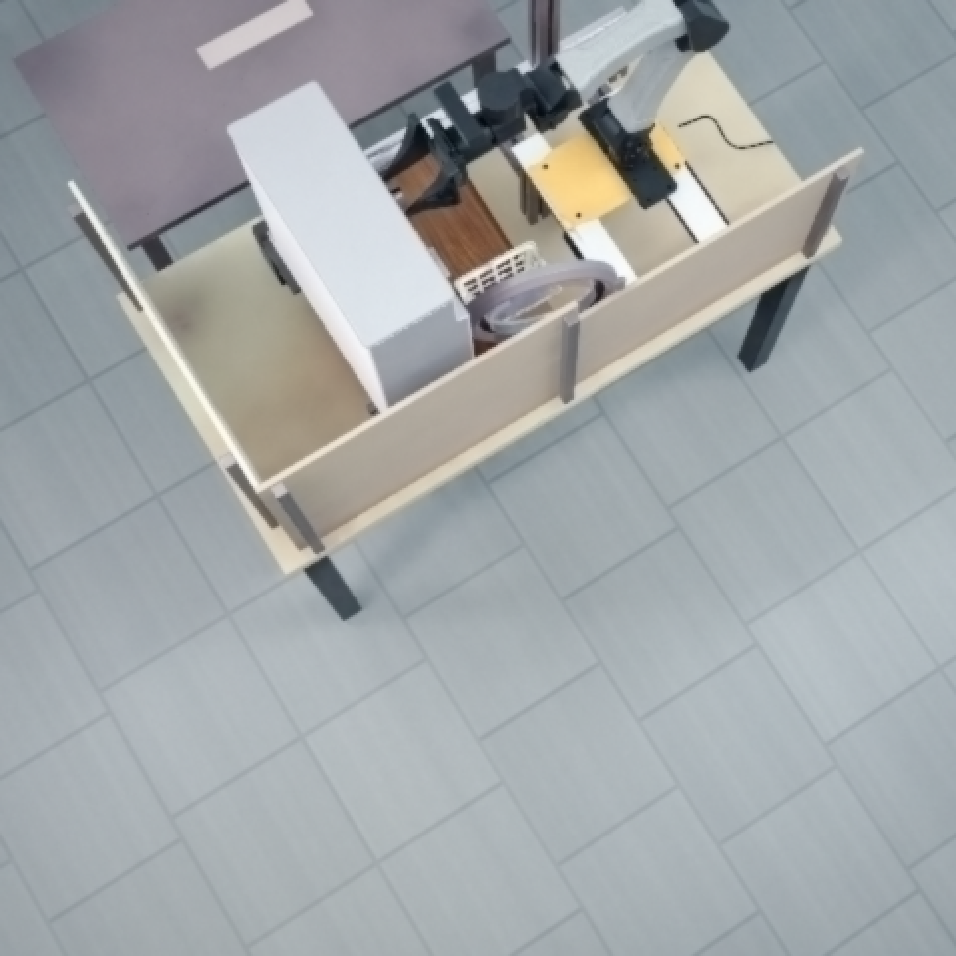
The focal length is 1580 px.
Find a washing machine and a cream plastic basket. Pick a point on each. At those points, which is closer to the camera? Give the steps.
Washing machine: at (347, 245), depth ≈ 214.2 cm
Cream plastic basket: at (500, 259), depth ≈ 260.0 cm
Compare the depths: 214.2 < 260.0
Answer: washing machine
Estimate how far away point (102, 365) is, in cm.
346.6
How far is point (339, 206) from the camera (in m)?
2.155
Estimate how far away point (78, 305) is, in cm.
349.6
